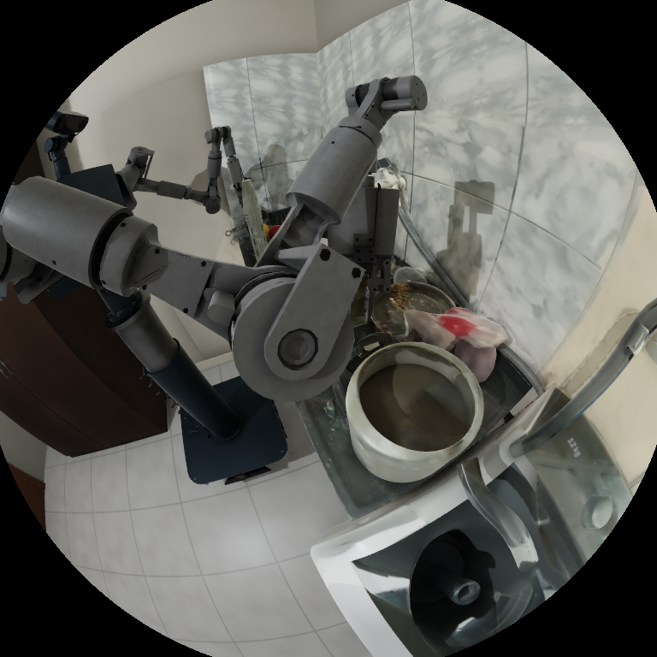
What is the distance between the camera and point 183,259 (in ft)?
0.399

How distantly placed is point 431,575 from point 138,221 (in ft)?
2.955

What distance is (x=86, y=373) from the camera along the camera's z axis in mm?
707

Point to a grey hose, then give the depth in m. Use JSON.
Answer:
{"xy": [463, 304], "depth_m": 0.559}

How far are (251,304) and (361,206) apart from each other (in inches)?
9.59

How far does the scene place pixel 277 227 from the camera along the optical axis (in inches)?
33.96

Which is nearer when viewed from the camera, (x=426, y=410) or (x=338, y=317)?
(x=338, y=317)

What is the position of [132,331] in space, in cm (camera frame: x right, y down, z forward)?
(-51.7, 0.8, 48.5)

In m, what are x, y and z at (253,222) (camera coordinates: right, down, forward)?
(-0.208, -0.294, 0.601)

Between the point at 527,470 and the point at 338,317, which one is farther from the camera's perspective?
the point at 527,470

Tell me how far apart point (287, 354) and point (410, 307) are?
0.507 m

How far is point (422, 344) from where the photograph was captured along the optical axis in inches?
14.48

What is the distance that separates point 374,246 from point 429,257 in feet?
1.314

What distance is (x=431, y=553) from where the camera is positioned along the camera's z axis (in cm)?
46.5

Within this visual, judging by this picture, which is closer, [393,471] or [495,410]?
[393,471]

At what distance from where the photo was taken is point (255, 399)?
115.0 centimetres

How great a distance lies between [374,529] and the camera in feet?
0.912

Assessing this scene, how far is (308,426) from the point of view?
444mm
